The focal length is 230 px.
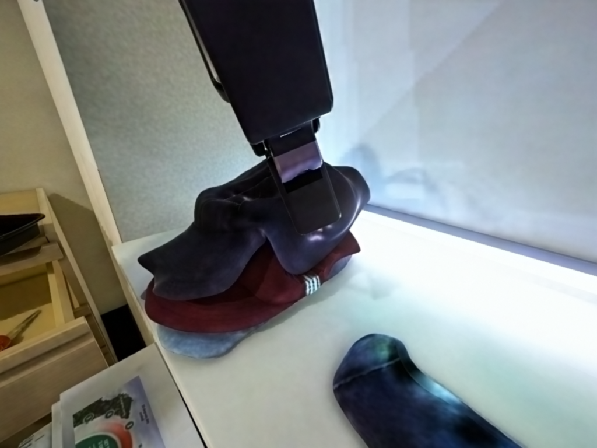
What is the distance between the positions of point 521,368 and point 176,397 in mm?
412

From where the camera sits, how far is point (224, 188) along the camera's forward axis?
0.279m

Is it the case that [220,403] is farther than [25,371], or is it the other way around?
[25,371]

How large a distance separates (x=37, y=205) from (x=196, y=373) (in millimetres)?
896

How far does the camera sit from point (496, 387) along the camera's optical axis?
7.37 inches

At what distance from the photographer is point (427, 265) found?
1.153 ft

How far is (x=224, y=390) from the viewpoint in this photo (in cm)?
18.3

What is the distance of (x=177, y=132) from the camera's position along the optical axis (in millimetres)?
421

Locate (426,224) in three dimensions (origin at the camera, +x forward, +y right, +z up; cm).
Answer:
(40.0, 22.3, -0.1)

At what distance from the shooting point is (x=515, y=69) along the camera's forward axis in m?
0.279

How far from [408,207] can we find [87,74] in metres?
0.540

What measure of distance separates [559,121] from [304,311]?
1.202 ft

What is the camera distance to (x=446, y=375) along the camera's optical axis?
196 mm

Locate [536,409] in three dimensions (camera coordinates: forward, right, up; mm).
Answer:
(173, 179, -139)

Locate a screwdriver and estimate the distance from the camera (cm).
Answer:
(5, 338), 45.8 cm

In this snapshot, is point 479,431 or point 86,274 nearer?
point 479,431

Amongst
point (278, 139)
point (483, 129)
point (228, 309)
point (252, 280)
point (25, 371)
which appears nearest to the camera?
point (278, 139)

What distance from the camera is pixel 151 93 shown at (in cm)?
37.8
